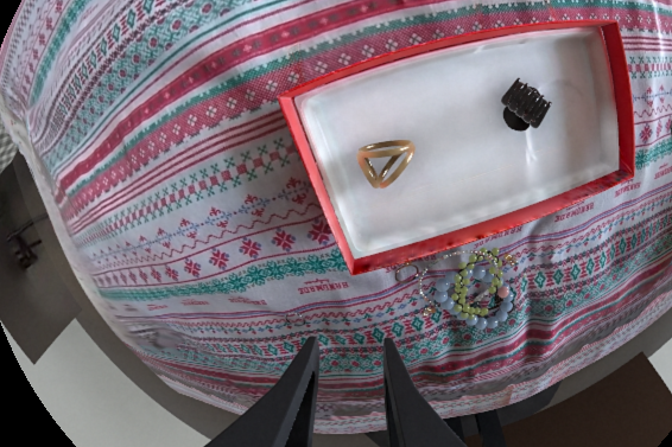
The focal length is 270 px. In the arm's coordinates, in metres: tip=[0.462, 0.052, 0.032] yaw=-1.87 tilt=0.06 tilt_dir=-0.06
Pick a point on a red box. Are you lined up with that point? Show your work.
Red box: pixel (449, 77)
Where the gripper would land: (359, 237)
Error right in the image: about 0.047 m
Error up in the image: about 0.109 m
Image right, in the arm's axes = (cos(yaw), sin(yaw)) = (cos(-1.87), sin(-1.87)) = (-0.295, -0.956)
Image up, in the arm's axes = (-sin(yaw), cos(yaw)) = (0.956, -0.295)
Move = error right * image right + error up * image up = 0.047 * (-0.295, -0.956) + 0.109 * (0.956, -0.295) = (0.090, -0.077) m
Goal = tip + move = (0.462, 0.052) + (0.090, -0.077) = (0.552, -0.025) m
Distance to move = sqrt(0.090^2 + (-0.077)^2) = 0.118 m
Lined up (within 0.02 m)? 0.118 >= 0.02, so no
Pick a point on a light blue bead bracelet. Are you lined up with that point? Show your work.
Light blue bead bracelet: pixel (501, 317)
Where the gripper would land: (359, 237)
Error right in the image: about 0.125 m
Error up in the image: about -0.077 m
Image right, in the arm's axes = (cos(yaw), sin(yaw)) = (cos(-1.87), sin(-1.87)) = (-0.295, -0.956)
Image up, in the arm's axes = (-sin(yaw), cos(yaw)) = (0.956, -0.295)
Move = error right * image right + error up * image up = 0.125 * (-0.295, -0.956) + (-0.077) * (0.956, -0.295) = (-0.110, -0.097) m
Goal = tip + move = (0.462, 0.052) + (-0.110, -0.097) = (0.352, -0.045) m
Distance to move = sqrt((-0.110)^2 + (-0.097)^2) = 0.147 m
Lined up (within 0.02 m)? 0.147 >= 0.02, so no
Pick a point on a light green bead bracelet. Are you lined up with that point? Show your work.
Light green bead bracelet: pixel (475, 312)
Where the gripper would land: (359, 237)
Error right in the image: about 0.100 m
Error up in the image: about -0.074 m
Image right, in the arm's axes = (cos(yaw), sin(yaw)) = (cos(-1.87), sin(-1.87)) = (-0.295, -0.956)
Image up, in the arm's axes = (-sin(yaw), cos(yaw)) = (0.956, -0.295)
Move = error right * image right + error up * image up = 0.100 * (-0.295, -0.956) + (-0.074) * (0.956, -0.295) = (-0.100, -0.074) m
Goal = tip + move = (0.462, 0.052) + (-0.100, -0.074) = (0.362, -0.022) m
Distance to move = sqrt((-0.100)^2 + (-0.074)^2) = 0.124 m
Lined up (within 0.02 m)? 0.124 >= 0.02, so no
